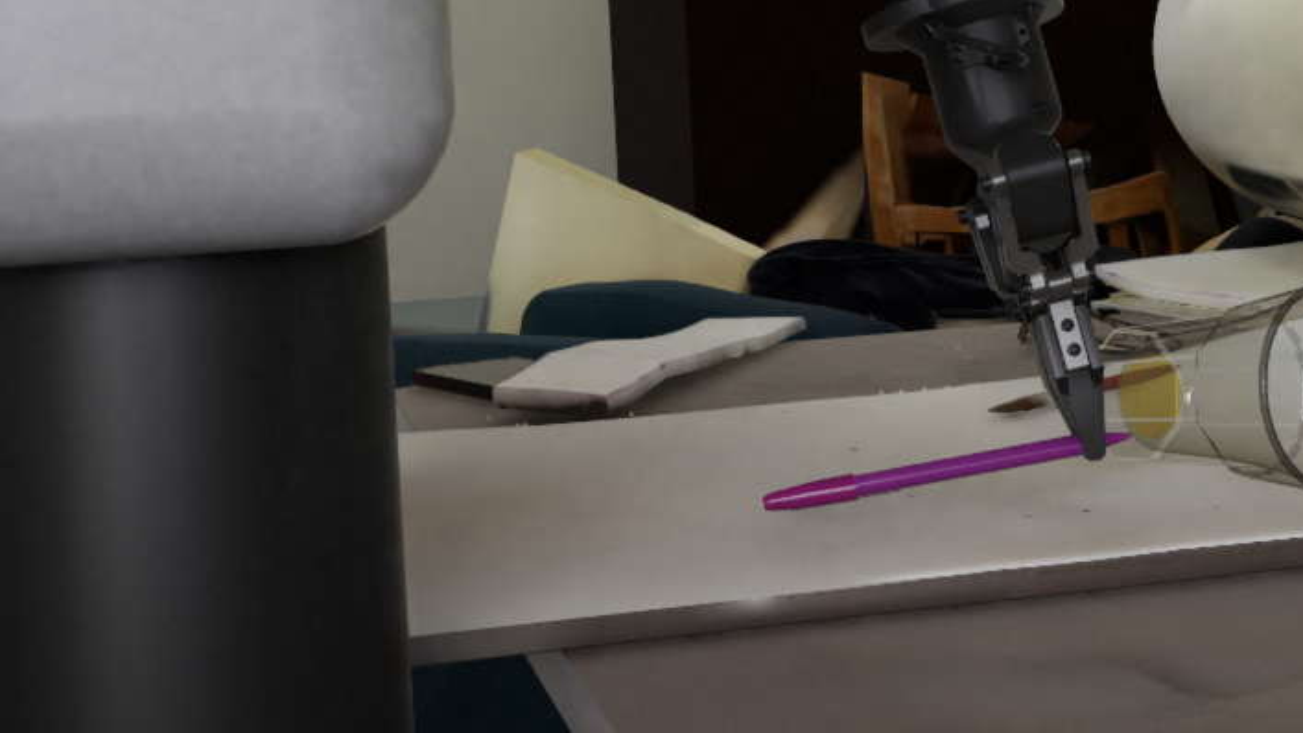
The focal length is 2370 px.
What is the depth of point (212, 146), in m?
0.598
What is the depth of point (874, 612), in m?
0.853
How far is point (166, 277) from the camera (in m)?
0.635
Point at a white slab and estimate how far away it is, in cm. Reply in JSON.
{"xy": [620, 374], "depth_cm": 138.4}
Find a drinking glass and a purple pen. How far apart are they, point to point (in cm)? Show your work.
Drinking glass: pixel (1220, 383), depth ≈ 98.3 cm
Purple pen: pixel (937, 472), depth ≈ 92.6 cm
Offset across the image ≈ 12.1 cm
Depth offset = 98.3 − 92.6 = 5.7 cm
Straight-line distance = √(offset across the image² + depth offset²) = √(12.1² + 5.7²) = 13.4 cm
